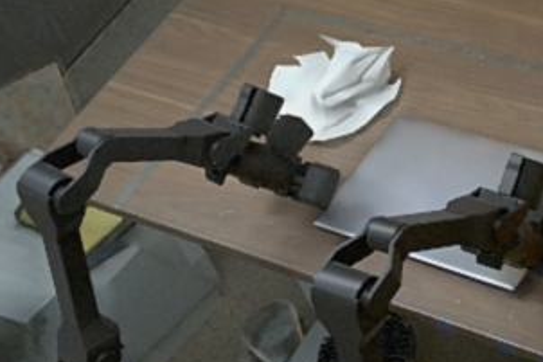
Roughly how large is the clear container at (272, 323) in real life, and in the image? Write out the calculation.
Physical size ≈ 13.7 cm
Opposite edges: (249, 309), (298, 349)
Apparent size = √((298 - 249)² + (349 - 309)²) = 63 px
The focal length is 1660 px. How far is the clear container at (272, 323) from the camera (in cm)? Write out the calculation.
Depth = focal length × physical size / apparent size = 1660 × 13.7 / 63 = 361.0 cm
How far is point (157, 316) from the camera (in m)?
3.551
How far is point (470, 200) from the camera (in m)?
2.041
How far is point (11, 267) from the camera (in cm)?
340.7
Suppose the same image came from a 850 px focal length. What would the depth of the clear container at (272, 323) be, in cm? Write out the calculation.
Depth = focal length × physical size / apparent size = 850 × 13.7 / 63 = 184.8 cm
